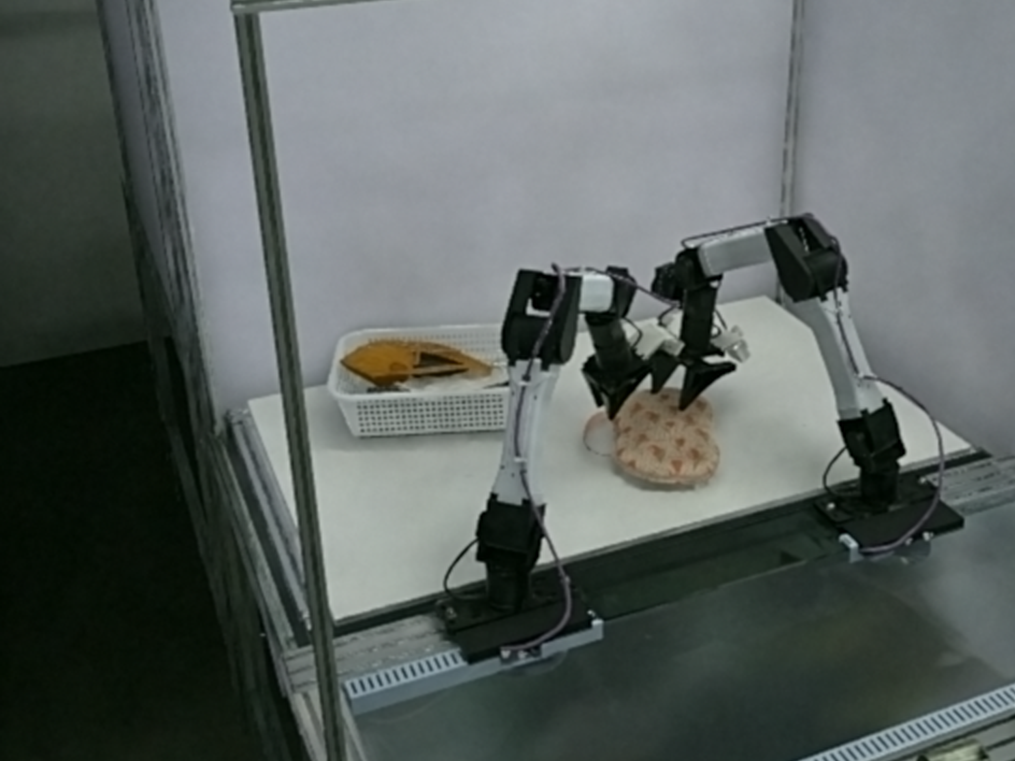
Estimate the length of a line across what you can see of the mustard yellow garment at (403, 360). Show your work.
Real size ≈ 22.7 cm
Edge pixels: (344, 368), (465, 353)
Apparent size = √((465 - 344)² + (368 - 353)²) = 122 px
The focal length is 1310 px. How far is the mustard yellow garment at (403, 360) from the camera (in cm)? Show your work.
Depth = focal length × real size / apparent size = 1310 × 22.7 / 122 = 243.7 cm
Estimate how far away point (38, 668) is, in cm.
313.8
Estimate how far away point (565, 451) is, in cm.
222.7
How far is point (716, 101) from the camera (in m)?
2.602
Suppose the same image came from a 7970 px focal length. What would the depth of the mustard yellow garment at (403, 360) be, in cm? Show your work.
Depth = focal length × real size / apparent size = 7970 × 22.7 / 122 = 1482.9 cm
